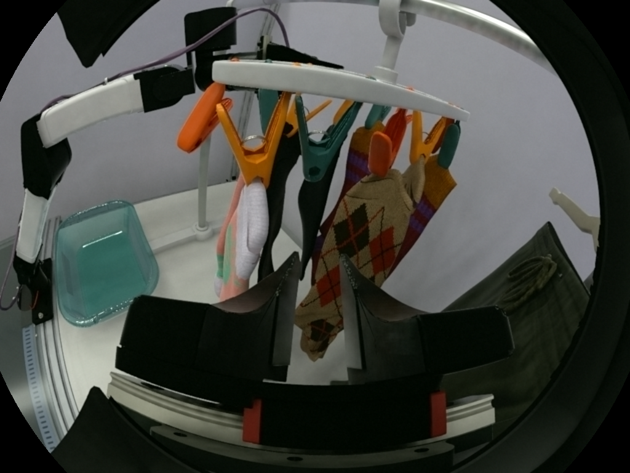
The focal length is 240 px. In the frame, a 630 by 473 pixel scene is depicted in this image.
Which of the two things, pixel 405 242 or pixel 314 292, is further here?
pixel 405 242

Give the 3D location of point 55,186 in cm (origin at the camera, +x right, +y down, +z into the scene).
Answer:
(-45.5, -8.7, 22.5)

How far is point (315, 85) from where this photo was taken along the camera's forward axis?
0.09 metres

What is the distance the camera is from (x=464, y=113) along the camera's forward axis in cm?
19.0

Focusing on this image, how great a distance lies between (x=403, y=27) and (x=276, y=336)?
0.26 metres

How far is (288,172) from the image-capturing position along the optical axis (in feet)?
0.84

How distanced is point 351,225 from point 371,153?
0.213 ft

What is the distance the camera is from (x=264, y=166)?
12.2 centimetres

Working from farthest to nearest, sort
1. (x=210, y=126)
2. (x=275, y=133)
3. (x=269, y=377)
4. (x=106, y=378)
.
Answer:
(x=106, y=378) → (x=210, y=126) → (x=275, y=133) → (x=269, y=377)

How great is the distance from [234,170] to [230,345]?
96.4cm

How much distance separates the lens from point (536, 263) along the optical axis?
166 millimetres

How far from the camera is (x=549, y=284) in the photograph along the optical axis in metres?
0.12

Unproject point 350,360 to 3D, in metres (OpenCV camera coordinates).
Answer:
(0.016, 0.055, 0.094)

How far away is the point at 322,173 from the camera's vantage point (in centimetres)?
14.6

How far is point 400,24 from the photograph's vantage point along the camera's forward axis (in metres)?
0.14

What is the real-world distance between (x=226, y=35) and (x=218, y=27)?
0.02m

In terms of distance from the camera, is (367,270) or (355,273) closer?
(355,273)
